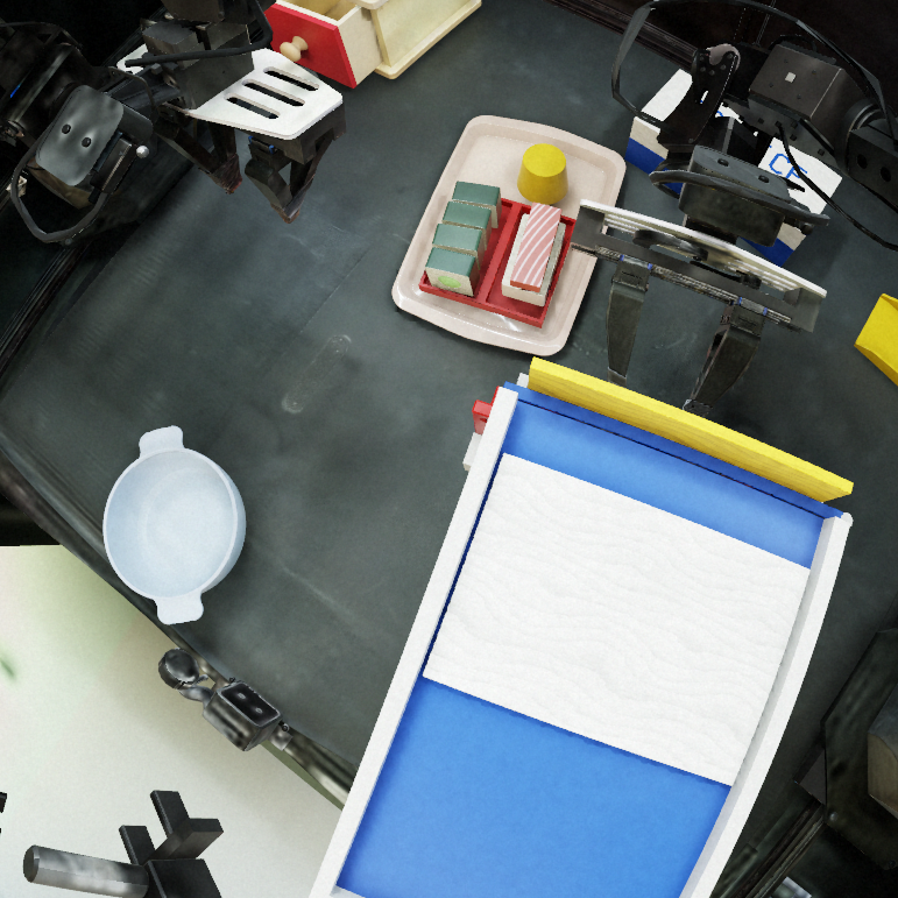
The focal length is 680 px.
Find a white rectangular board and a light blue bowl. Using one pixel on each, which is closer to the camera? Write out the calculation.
White rectangular board: at (673, 687), depth ≈ 26.3 cm
Light blue bowl: at (148, 546), depth ≈ 55.8 cm
Compare the depths: 26.3 < 55.8
Answer: white rectangular board
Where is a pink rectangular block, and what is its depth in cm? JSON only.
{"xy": [534, 234], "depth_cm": 48.7}
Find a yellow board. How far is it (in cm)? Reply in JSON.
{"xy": [546, 379], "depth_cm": 26.5}
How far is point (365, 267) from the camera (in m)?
0.548
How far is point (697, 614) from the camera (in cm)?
26.3
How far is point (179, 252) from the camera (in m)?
0.579
